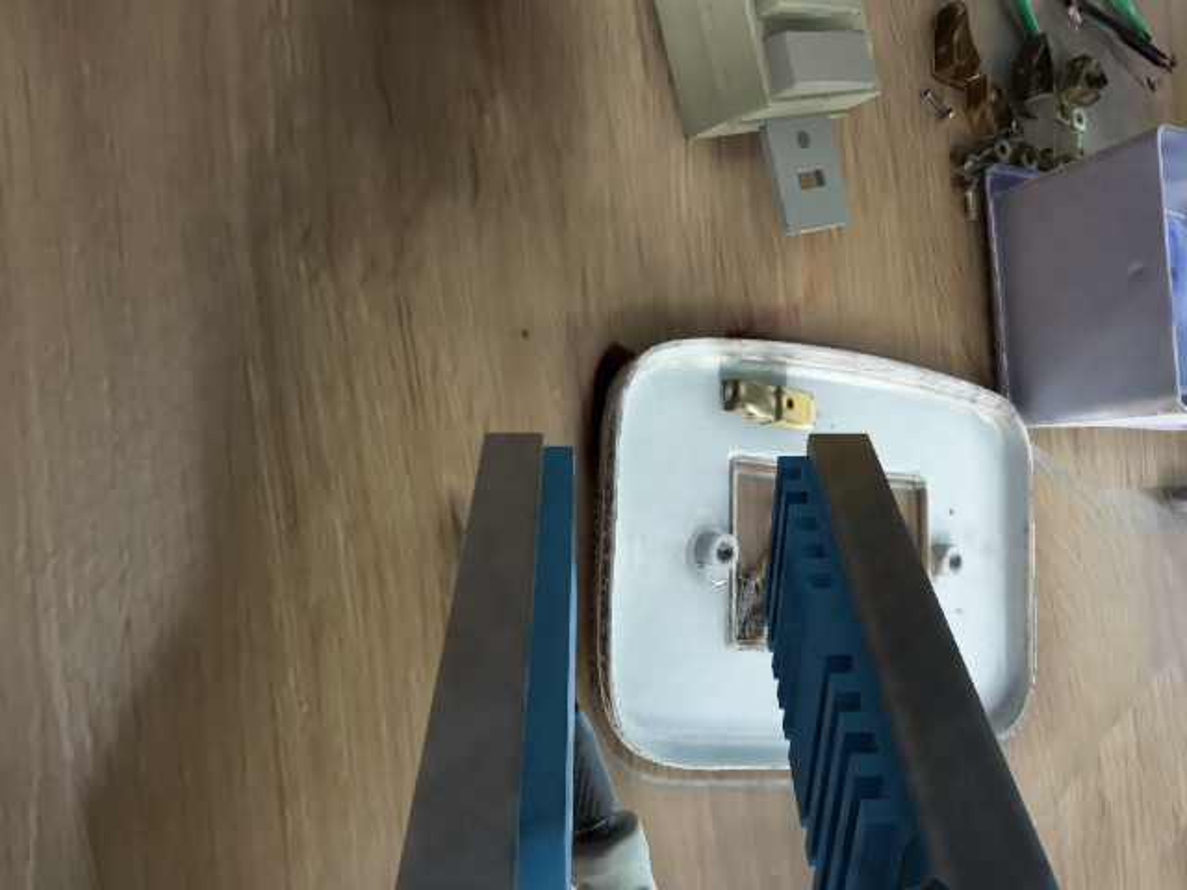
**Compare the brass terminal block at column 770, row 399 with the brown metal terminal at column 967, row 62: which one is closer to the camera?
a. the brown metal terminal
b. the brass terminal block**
b.

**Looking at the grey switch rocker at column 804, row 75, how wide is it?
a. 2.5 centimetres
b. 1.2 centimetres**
b.

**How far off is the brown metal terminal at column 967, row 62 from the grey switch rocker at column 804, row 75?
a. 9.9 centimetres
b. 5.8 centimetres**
a.

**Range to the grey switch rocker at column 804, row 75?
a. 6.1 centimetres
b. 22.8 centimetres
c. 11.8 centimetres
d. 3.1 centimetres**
b.

